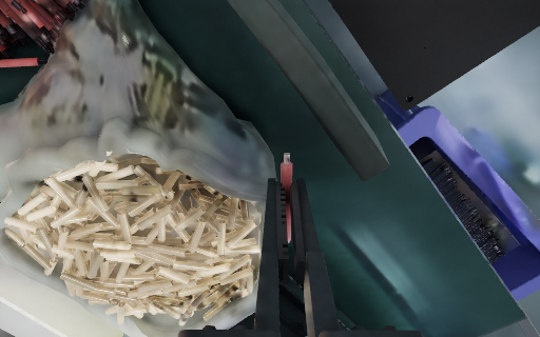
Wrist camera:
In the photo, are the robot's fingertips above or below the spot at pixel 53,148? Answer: In the photo, the robot's fingertips are below the spot at pixel 53,148.
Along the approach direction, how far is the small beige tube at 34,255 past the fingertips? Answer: About 26 millimeters along the axis.
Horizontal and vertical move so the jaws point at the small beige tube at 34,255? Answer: 148 millimeters left and 63 millimeters down should do it.
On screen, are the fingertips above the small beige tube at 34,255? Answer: Yes.
